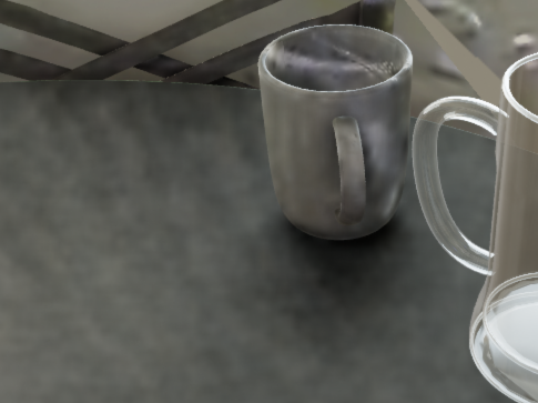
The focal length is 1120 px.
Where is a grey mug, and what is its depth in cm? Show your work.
Pixel: (355, 71)
Edges: (335, 24), (335, 239)
Apparent size = 239 - 24 = 215 px
Real size: about 12.9 cm
Distance = focal length * real size / apparent size = 1120 * 12.9 / 215 = 67.2 cm
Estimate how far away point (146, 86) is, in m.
0.840
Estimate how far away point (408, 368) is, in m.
0.571
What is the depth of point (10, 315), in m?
0.603
